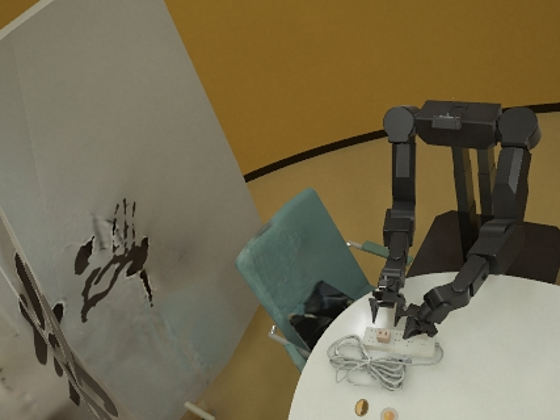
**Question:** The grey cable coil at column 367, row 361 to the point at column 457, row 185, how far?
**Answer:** 2.9 ft

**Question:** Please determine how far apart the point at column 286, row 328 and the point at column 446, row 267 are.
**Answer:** 2.8 ft

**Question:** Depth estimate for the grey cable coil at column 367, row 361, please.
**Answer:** 5.8 ft

